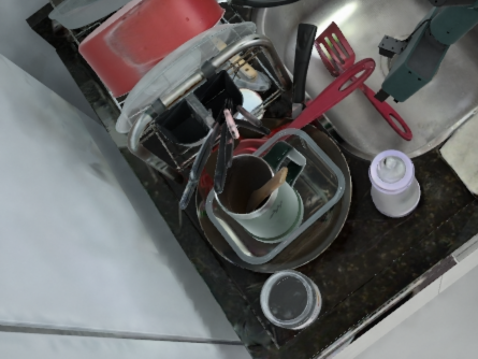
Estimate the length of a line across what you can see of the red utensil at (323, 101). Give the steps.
Actual span: about 16.1 cm
Endpoints: (294, 127), (373, 59)
Apparent span = sqrt((373 - 294)^2 + (127 - 59)^2) = 104 px
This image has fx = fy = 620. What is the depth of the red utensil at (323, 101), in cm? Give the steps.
Distance from the camera = focal length * actual span / apparent span = 620 * 16.1 / 104 = 96.0 cm
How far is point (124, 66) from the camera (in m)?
0.763
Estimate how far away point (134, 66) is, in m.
0.760
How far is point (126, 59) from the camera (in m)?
0.757
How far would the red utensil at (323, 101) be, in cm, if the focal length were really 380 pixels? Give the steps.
Distance from the camera = focal length * actual span / apparent span = 380 * 16.1 / 104 = 58.8 cm
